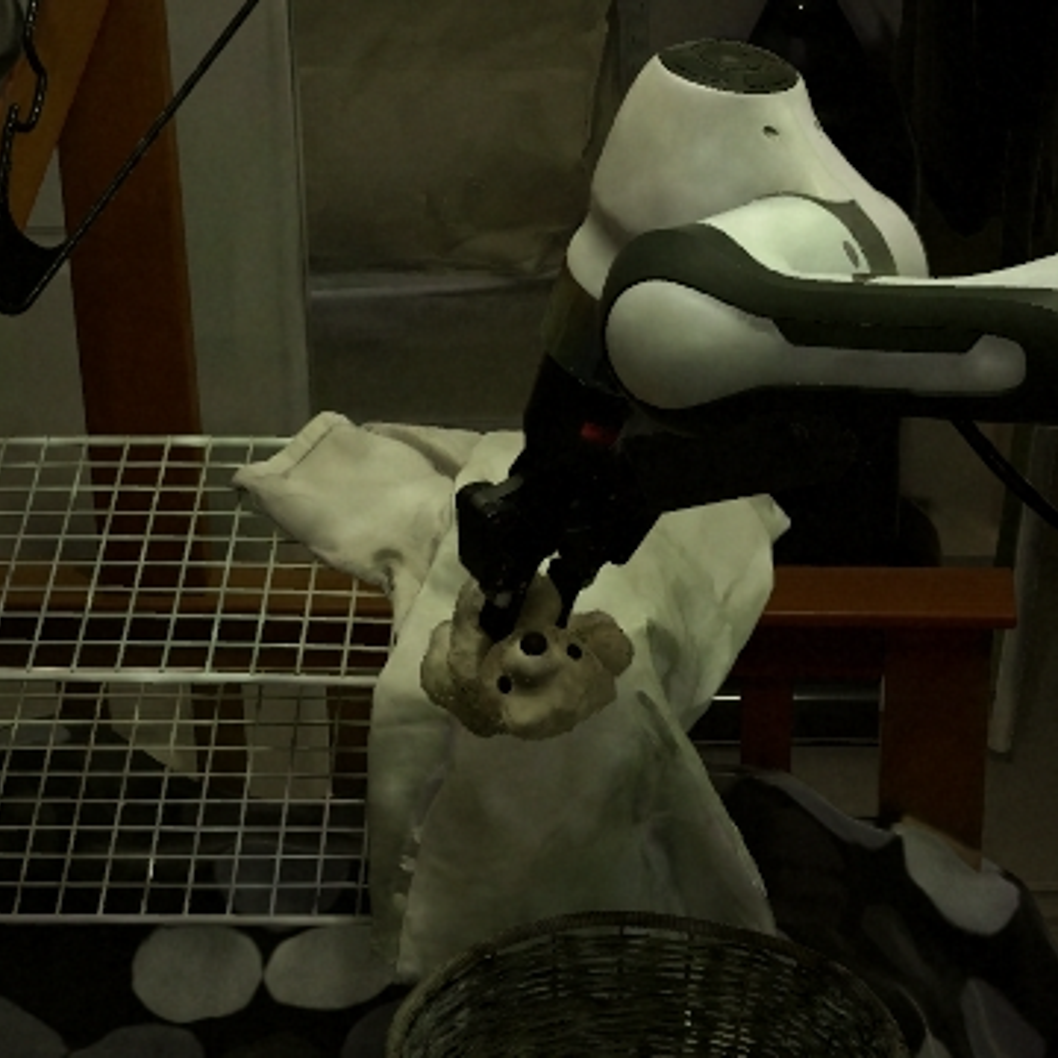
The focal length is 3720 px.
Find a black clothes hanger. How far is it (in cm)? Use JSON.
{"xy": [10, 271], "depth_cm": 197.3}
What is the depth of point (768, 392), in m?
1.697
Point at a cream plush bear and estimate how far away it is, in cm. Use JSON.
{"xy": [542, 677], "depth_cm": 195.5}
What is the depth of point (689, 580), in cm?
229.2
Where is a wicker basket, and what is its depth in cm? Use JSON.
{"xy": [418, 1027], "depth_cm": 203.8}
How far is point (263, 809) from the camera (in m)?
2.692
